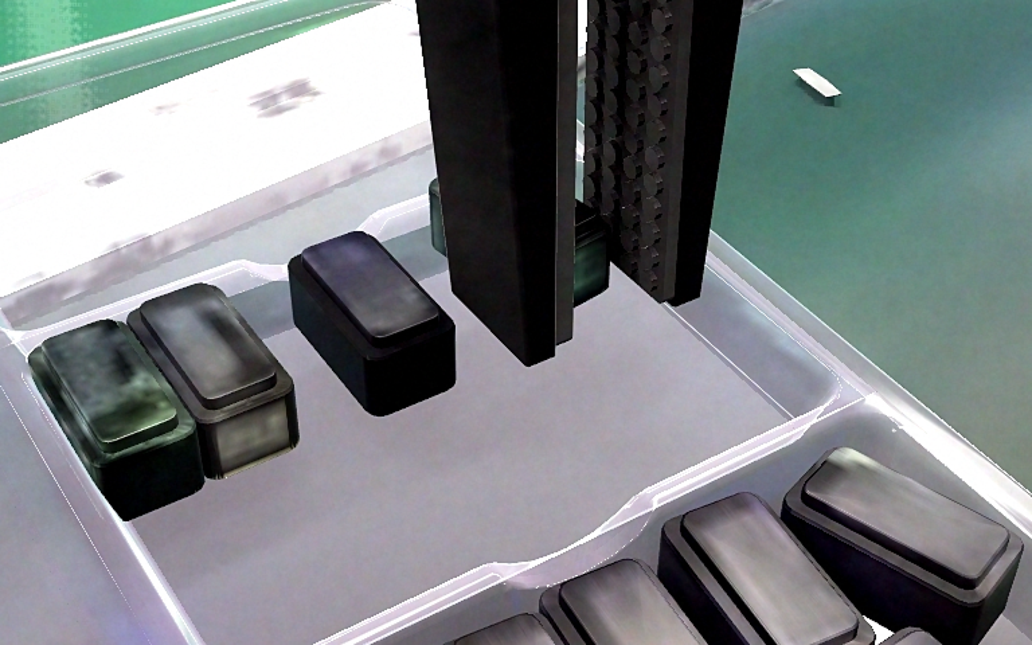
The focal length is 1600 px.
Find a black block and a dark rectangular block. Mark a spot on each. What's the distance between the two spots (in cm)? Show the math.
Black block: at (391, 324), depth ≈ 22.0 cm
Dark rectangular block: at (120, 445), depth ≈ 20.3 cm
Gap across the image ≈ 3.6 cm
Depth gap = 22.0 − 20.3 = 1.7 cm
Total distance = √(gap across the image² + depth gap²) = √(3.6² + 1.7²) = 4.0 cm
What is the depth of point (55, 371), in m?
0.21
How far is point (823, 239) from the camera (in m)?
0.27
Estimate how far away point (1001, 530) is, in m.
0.19
